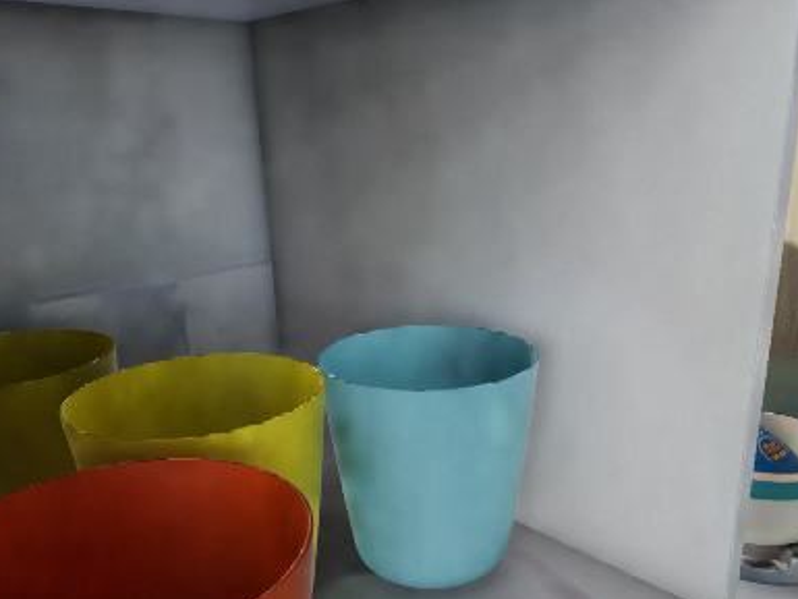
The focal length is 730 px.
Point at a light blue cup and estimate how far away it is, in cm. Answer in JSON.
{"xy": [442, 467], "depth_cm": 23.5}
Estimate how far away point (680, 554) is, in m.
0.26
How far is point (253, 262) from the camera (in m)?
0.40
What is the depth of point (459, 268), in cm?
30.0
